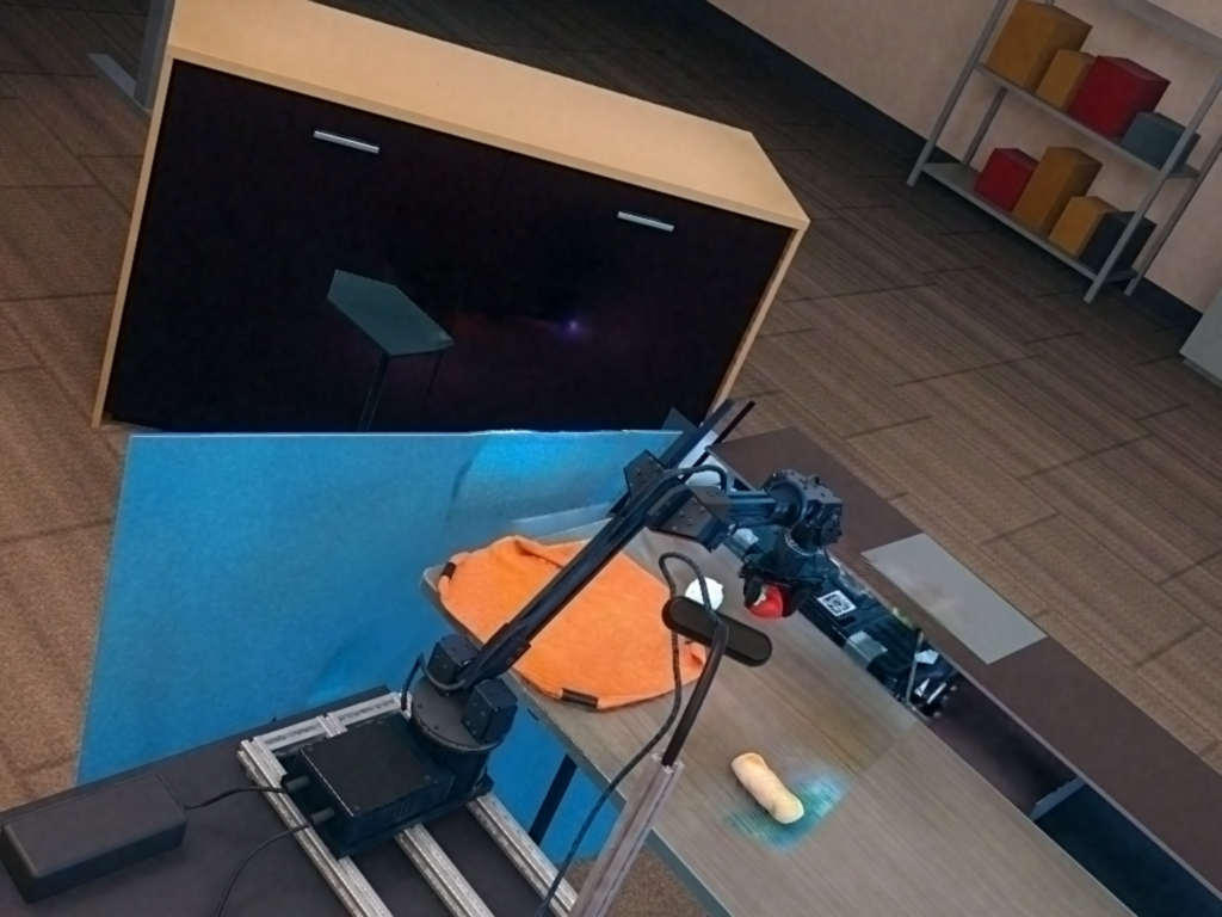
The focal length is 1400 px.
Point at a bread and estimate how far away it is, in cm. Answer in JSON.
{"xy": [757, 768], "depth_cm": 145.7}
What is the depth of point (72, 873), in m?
1.13
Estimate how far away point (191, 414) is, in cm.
285.0
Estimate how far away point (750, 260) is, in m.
2.88
